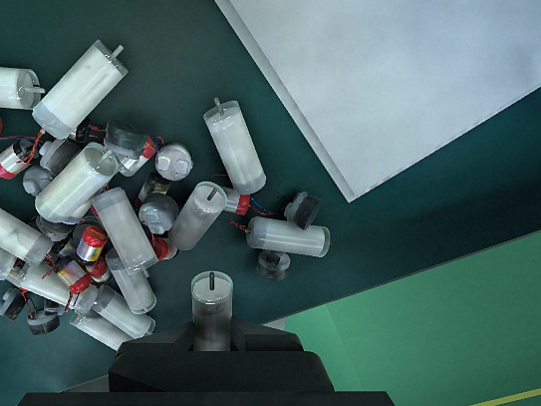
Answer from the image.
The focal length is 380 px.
The sideways correction needed to align the end effector with the translucent tube at (127,226) is 51 mm to the left.
Along the tool axis, the translucent tube at (127,226) sits beyond the tool tip by 31 mm.
